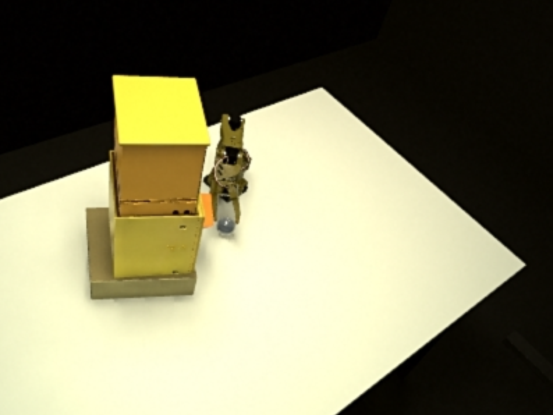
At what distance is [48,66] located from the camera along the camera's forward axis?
2319mm

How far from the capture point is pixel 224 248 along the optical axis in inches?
57.02

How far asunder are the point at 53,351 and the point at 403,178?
114.0cm

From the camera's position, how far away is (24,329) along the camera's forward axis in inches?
46.39

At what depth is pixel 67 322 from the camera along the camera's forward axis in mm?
1212

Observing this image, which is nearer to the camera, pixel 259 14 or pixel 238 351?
pixel 238 351

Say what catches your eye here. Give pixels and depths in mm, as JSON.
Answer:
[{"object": "yellow vending machine", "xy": [151, 185], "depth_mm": 1050}, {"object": "rectangular block", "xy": [95, 216], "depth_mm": 1330}]

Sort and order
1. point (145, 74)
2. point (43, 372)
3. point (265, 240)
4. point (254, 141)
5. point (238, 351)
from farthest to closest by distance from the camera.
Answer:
1. point (145, 74)
2. point (254, 141)
3. point (265, 240)
4. point (238, 351)
5. point (43, 372)

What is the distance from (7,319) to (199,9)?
1895 millimetres

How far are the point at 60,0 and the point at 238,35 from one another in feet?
3.366

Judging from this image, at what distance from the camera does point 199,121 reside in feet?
3.391

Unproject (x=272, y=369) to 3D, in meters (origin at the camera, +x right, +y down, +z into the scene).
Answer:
(-0.010, 0.362, 1.252)

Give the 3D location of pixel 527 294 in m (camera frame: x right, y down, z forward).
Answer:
(1.141, 0.399, 2.628)

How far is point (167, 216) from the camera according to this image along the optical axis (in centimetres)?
111.8

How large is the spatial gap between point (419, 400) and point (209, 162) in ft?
4.036

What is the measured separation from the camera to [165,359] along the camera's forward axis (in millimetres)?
1208

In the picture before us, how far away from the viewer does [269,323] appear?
133.0 centimetres

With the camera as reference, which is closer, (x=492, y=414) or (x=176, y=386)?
(x=176, y=386)
